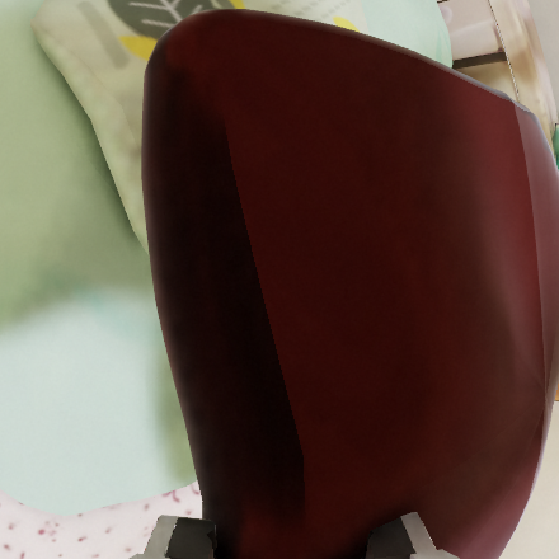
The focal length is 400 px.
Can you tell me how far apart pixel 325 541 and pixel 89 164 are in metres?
0.184

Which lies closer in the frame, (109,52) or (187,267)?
(187,267)

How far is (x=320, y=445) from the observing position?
0.230ft

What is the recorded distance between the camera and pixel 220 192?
0.068 metres

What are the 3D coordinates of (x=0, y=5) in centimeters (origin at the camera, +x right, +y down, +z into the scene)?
(-13.5, -13.2, 12.5)

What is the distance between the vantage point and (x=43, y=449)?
17.1 centimetres

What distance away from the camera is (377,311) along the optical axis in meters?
0.076

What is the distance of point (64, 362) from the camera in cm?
17.7

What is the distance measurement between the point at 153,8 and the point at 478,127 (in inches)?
6.09

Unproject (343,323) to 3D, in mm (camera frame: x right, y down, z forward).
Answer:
(12, 8, 72)

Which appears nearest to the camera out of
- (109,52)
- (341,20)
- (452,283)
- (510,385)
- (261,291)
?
(261,291)

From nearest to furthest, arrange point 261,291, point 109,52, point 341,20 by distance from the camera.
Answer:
point 261,291
point 109,52
point 341,20

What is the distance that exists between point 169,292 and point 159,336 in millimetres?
147

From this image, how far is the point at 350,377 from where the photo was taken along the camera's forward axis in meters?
0.073

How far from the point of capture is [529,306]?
5.01 inches

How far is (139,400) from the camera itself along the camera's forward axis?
20.7cm

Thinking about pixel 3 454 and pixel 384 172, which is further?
pixel 3 454

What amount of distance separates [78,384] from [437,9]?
55.4 centimetres

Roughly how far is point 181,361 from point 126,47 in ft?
0.501

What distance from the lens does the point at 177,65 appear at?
72 mm

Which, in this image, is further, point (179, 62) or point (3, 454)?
point (3, 454)

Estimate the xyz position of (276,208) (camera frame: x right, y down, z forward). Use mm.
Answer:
(-1, -13, 71)
